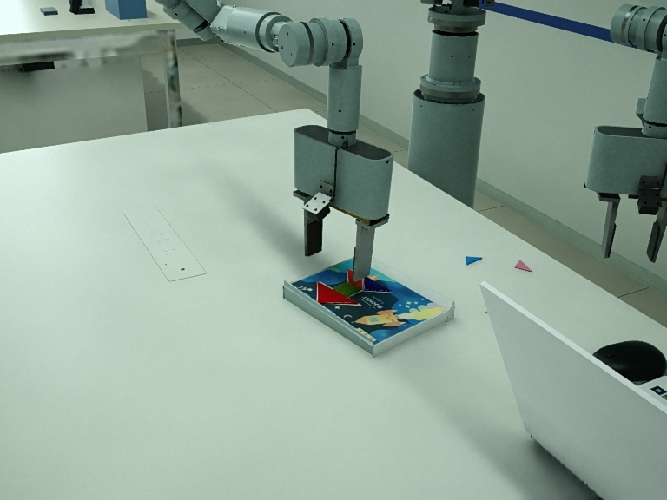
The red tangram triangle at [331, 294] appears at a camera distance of 107.5 cm.
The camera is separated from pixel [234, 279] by 115.9 cm.
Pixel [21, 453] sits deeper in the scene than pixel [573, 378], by 17.2 cm.
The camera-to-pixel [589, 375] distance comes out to 60.7 cm.
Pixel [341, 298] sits 106.8 cm from the camera.
